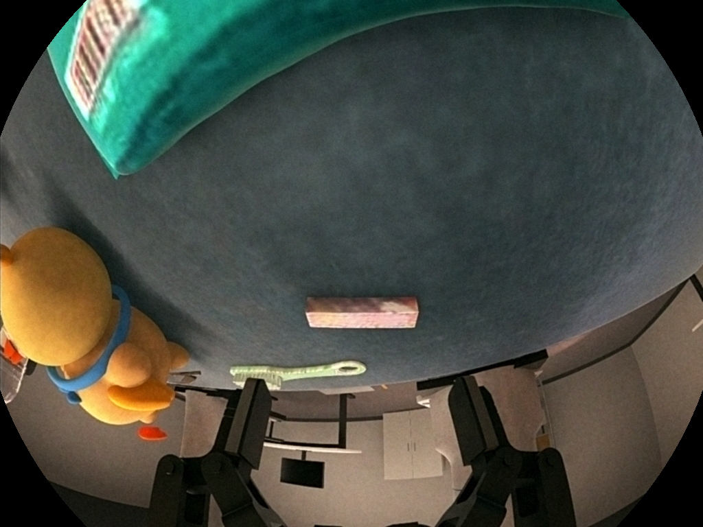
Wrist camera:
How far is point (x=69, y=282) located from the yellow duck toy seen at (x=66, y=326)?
about 28 mm
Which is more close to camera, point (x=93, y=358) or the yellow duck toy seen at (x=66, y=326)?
the yellow duck toy seen at (x=66, y=326)
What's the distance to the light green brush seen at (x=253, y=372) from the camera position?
about 246 mm
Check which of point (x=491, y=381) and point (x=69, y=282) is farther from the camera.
point (x=491, y=381)
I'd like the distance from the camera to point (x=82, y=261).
about 101 mm
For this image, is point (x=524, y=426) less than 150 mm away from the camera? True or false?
false
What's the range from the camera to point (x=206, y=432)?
about 347 mm
